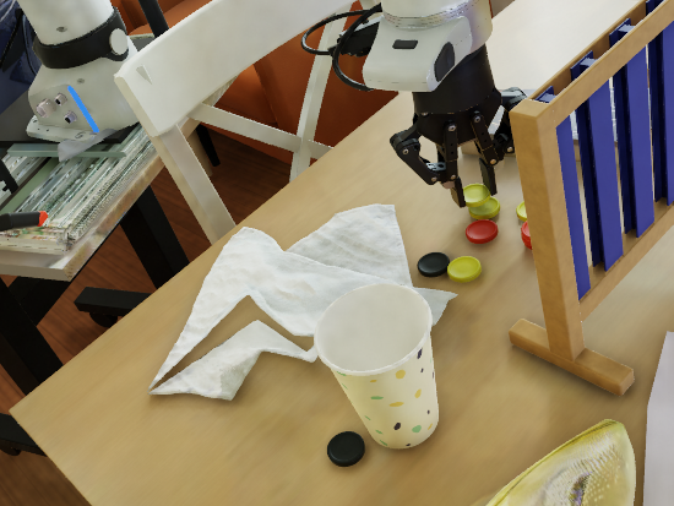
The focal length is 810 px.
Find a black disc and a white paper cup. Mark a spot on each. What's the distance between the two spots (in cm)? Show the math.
Black disc: pixel (343, 447), depth ≈ 65.8 cm
White paper cup: pixel (379, 373), depth ≈ 56.5 cm
Gap across the image ≈ 7.7 cm
Depth gap = 65.8 - 56.5 = 9.3 cm
Total distance = sqrt(gap across the image^2 + depth gap^2) = sqrt(7.7^2 + 9.3^2) = 12.1 cm
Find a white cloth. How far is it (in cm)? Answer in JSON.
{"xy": [363, 256], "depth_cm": 81.8}
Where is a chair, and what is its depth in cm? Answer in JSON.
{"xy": [207, 53], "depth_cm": 102.4}
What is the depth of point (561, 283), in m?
0.585
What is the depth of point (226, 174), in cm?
248.0
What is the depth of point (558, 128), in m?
0.525
